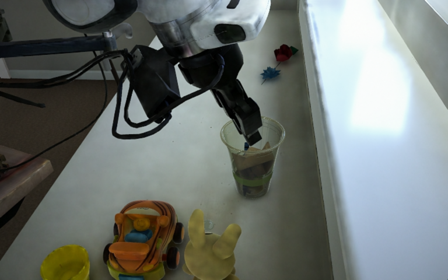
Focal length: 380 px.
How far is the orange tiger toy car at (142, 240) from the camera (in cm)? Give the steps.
Physical size ≈ 9.4 cm
Edges: (113, 240), (183, 240)
Size in the image = 183 − 113 = 70 px
Distance from the camera = focal length × physical size ÷ size in the image = 380 × 9.4 ÷ 70 = 51.0 cm
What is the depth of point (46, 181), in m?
1.99
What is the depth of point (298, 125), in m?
0.78
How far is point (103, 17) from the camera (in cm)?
39.1
